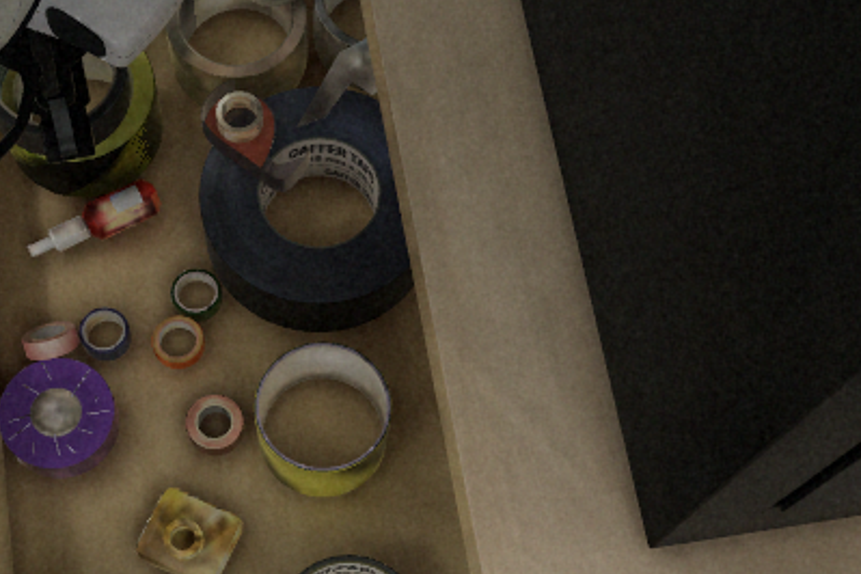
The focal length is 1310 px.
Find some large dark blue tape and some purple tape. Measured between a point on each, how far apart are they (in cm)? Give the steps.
Large dark blue tape: at (344, 283), depth ~ 82.3 cm
Purple tape: at (42, 428), depth ~ 82.5 cm
Difference in the image plane ~ 21.1 cm
Depth difference = 82.5 - 82.3 = 0.2 cm
Distance = sqrt(difference in the image plane**2 + depth difference**2) = sqrt(21.1**2 + 0.2**2) = 21.1 cm
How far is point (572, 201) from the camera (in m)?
0.700
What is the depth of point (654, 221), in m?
0.575
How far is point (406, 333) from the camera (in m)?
0.867
